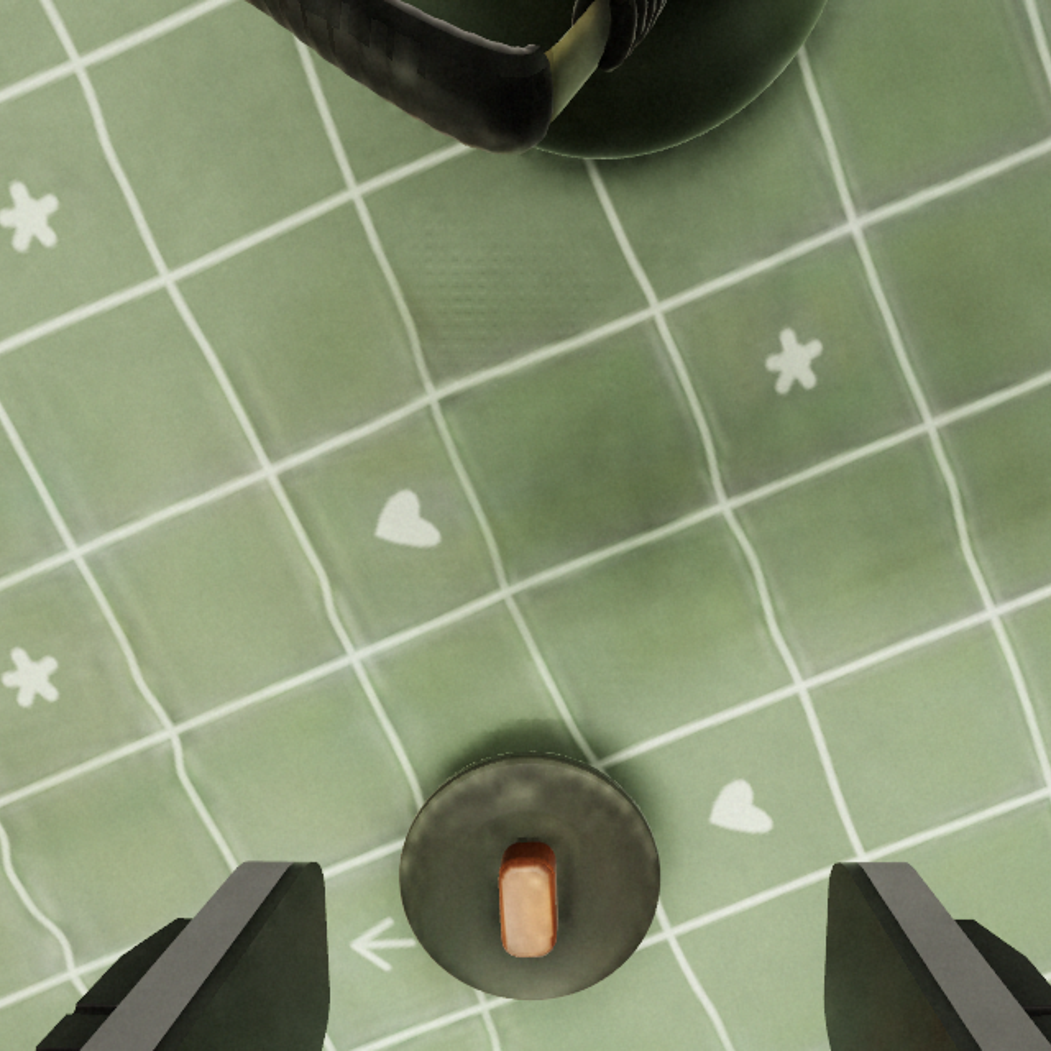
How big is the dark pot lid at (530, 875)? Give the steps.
True size ≈ 5.8 cm
Edge pixels: (399, 875), (660, 875)
Size in pixels = 660 − 399 = 261 px
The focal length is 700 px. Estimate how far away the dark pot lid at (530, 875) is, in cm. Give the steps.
Distance from the camera = focal length × true size ÷ size in pixels = 700 × 5.8 ÷ 261 = 15.6 cm
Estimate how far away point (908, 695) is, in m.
0.167
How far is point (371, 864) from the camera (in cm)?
17.2
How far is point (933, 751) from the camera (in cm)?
16.9
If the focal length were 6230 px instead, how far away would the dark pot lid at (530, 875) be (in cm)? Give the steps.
Distance from the camera = focal length × true size ÷ size in pixels = 6230 × 5.8 ÷ 261 = 138.4 cm
